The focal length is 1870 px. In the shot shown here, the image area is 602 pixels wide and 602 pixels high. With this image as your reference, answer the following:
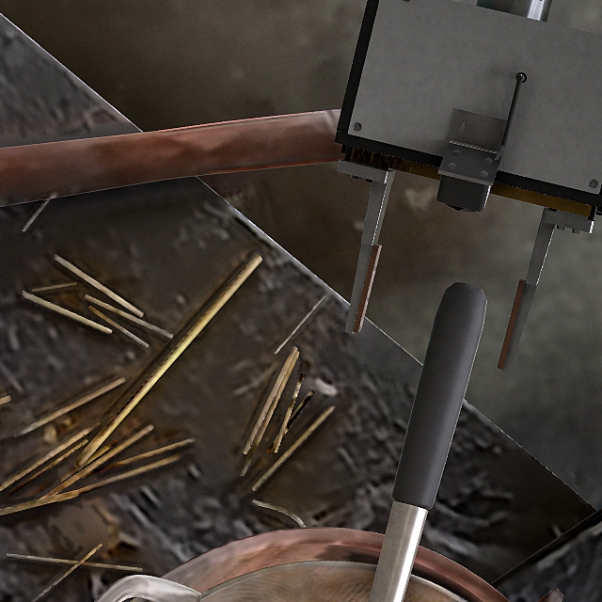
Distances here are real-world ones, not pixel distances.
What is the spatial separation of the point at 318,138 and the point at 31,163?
0.624ft

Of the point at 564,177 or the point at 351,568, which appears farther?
the point at 351,568

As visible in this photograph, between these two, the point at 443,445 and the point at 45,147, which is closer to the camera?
the point at 443,445

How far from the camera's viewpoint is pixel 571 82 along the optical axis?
0.927 metres

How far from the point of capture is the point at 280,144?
124.0 cm

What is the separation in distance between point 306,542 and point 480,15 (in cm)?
30.9

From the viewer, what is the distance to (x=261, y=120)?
1248 mm

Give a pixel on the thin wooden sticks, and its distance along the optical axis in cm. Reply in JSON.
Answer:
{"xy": [136, 436], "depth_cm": 119.7}

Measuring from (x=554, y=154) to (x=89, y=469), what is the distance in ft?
1.346

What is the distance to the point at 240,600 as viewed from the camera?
1012 mm

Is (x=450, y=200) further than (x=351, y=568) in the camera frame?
No

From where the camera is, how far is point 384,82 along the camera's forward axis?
0.940 metres

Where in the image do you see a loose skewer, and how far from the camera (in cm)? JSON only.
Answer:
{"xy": [221, 302], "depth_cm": 122.8}

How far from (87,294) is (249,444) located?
149mm

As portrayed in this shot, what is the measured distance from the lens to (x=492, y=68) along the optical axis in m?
0.932

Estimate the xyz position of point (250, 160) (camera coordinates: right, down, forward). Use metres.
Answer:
(-0.033, -0.093, 1.241)

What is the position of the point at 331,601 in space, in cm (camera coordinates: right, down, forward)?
(1.7, 16.4, 102.1)

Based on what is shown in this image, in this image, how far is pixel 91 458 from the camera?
1.197 metres

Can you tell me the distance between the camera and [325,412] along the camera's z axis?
3.952 feet
